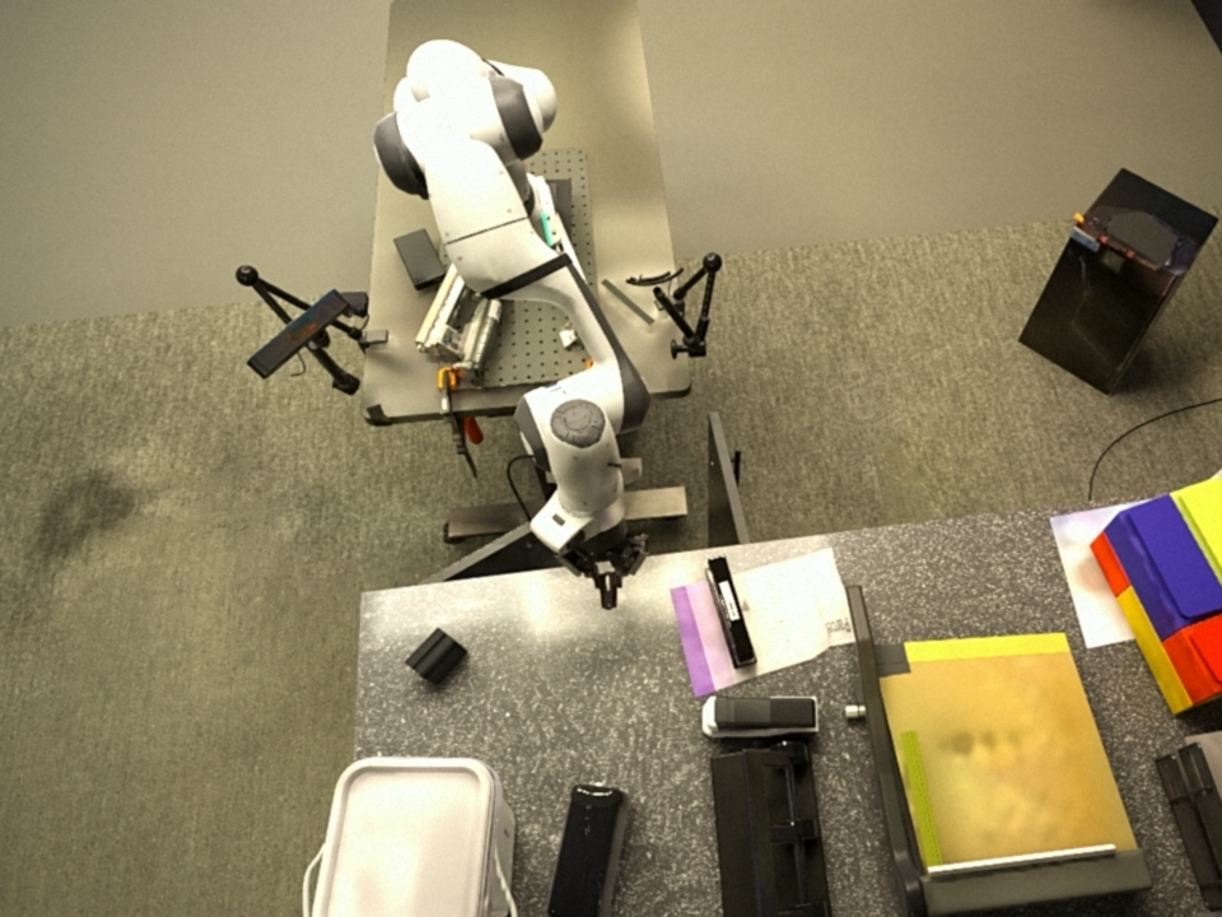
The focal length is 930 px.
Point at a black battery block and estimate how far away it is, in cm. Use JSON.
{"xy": [439, 659], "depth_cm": 134.1}
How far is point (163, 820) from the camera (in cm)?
208.8
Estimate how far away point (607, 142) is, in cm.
200.3
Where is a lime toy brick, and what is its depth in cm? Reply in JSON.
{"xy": [1198, 501], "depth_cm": 138.1}
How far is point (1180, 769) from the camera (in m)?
1.339
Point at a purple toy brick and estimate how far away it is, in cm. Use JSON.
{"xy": [1180, 603], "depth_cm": 130.6}
